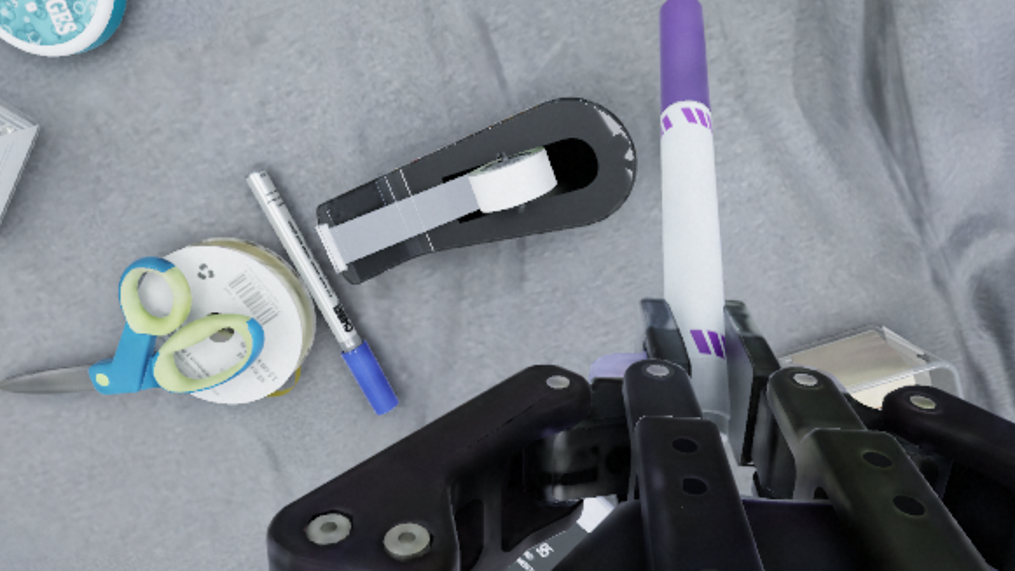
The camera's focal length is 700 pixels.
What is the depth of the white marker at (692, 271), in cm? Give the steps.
Physical size ≈ 1.4 cm
Edges: (663, 273), (722, 270)
Apparent size = √((722 − 663)² + (273 − 270)²) = 59 px
Depth = focal length × physical size ÷ apparent size = 700 × 1.4 ÷ 59 = 16.6 cm
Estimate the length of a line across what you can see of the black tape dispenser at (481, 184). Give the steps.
Physical size ≈ 15.8 cm
Edges: (316, 227), (633, 146)
Apparent size = √((633 − 316)² + (227 − 146)²) = 327 px
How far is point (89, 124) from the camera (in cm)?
39.8
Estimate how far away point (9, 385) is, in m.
0.443
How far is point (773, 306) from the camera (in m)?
0.420
